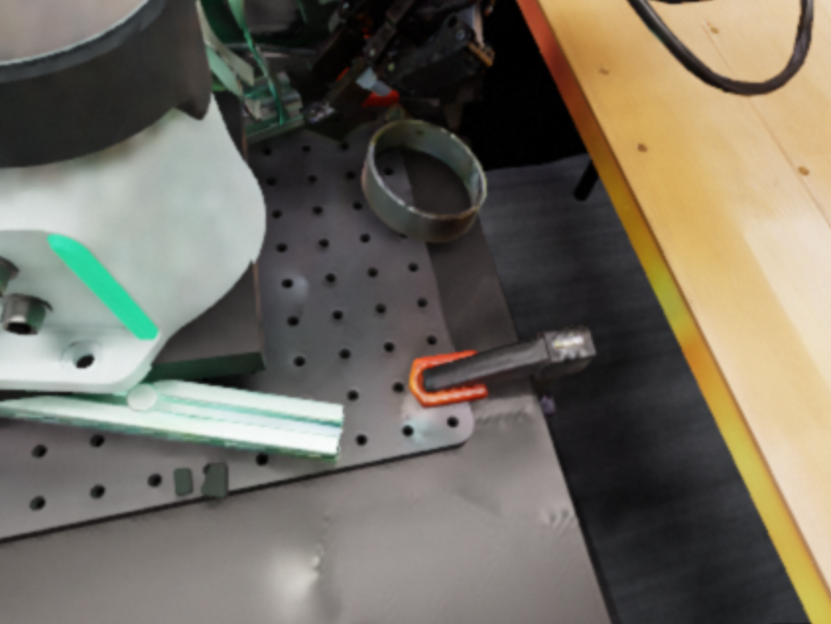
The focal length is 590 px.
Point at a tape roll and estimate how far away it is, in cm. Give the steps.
Location: (434, 227)
Edge pixels: (368, 151), (478, 211)
Size in the image = √((478 − 368)² + (211 − 151)²) = 125 px
Real size ≈ 7.8 cm
Distance from the camera = focal length × real size / size in the image = 590 × 7.8 / 125 = 36.8 cm
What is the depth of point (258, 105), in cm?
36.8
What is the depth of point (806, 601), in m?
0.334
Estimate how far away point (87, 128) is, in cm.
18.3
